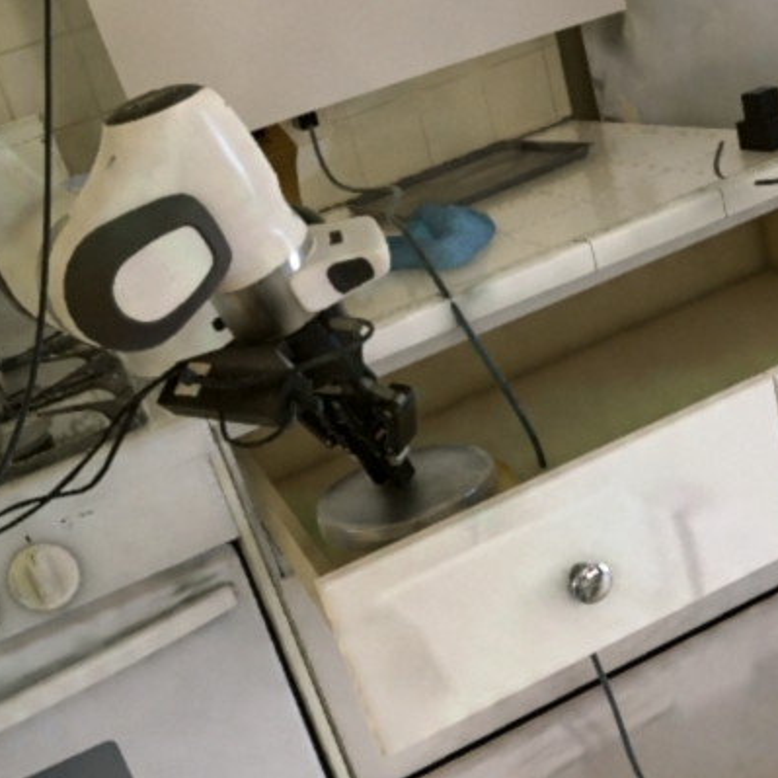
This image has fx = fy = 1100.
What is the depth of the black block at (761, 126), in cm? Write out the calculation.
Actual size ≈ 7.0 cm
Endpoints: (756, 88), (766, 152)
Apparent size = √((766 - 756)² + (152 - 88)²) = 65 px
Distance = focal length × actual size / apparent size = 1100 × 7.0 / 65 = 118.5 cm
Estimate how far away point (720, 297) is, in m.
1.341
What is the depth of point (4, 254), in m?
0.750
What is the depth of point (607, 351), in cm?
129.2
